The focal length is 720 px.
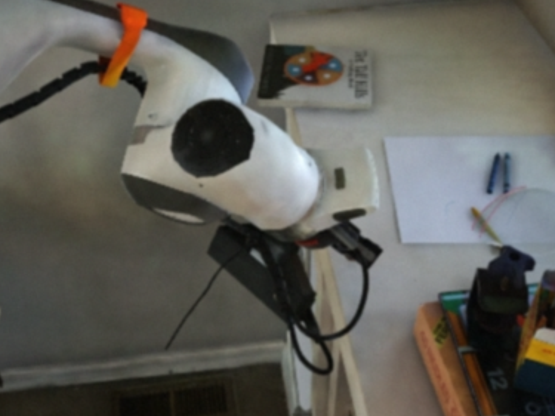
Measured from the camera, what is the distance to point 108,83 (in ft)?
2.222

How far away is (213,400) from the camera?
199.6 cm

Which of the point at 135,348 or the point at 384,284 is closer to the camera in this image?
the point at 384,284

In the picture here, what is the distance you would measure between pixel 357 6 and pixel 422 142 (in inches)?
15.82

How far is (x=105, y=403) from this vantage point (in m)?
1.989

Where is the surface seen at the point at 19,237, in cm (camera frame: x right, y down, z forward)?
(-59.8, 6.9, 166.5)

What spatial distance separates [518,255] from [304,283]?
0.204 meters

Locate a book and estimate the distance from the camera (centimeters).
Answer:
(273, 68), 120.5 centimeters

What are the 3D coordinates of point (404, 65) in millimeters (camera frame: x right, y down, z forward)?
(216, -241, 1235)

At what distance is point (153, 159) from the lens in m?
0.640

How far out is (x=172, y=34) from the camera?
26.27 inches

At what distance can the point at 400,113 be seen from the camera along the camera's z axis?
1.142 m

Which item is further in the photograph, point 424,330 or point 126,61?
point 424,330

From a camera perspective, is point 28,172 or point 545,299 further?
point 28,172

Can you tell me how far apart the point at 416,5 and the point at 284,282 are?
2.768 feet

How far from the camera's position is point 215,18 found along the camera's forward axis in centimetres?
134.1

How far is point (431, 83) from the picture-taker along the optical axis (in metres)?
1.198

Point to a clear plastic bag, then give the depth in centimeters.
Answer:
(515, 221), 89.5 centimeters

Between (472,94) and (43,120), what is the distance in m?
0.832
